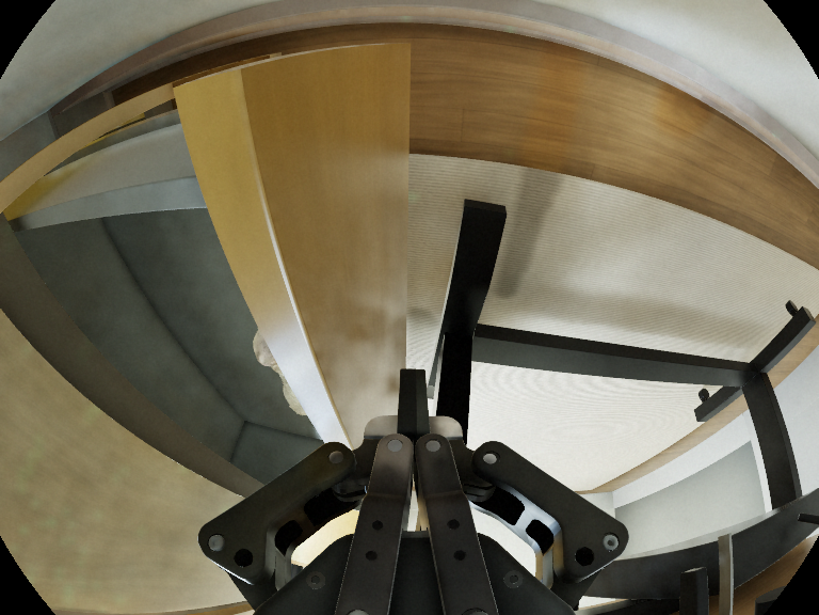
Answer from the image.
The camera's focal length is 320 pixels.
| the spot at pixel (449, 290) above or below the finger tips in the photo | Above. |
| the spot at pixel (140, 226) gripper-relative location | 338 millimeters to the left, 45 millimeters up, 199 millimeters forward. |
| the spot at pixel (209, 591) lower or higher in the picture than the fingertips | Lower. |
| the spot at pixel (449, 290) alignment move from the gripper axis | 68 millimeters to the right, 143 millimeters down. |
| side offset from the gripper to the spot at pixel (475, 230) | 100 millimeters to the right. |
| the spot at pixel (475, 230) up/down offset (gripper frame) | 27 millimeters down. |
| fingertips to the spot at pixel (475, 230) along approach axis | 370 millimeters. |
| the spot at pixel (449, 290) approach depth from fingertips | 392 millimeters. |
